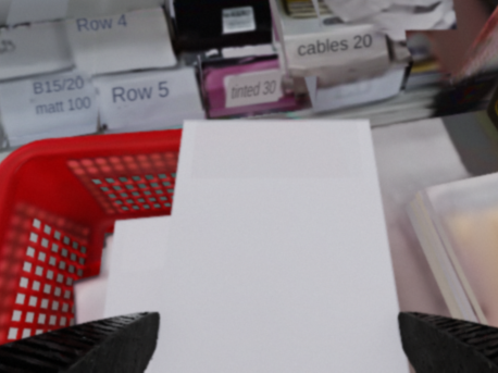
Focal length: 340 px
Camera frame vertical offset sign from the tool axis for the red basket located at 32,187 ... Up.
the red basket located at 32,187 L-R distance from jaws ... 0.134 metres to the left.
fingers to the red basket located at 32,187 forward along the gripper's pointing direction ... 0.050 metres.
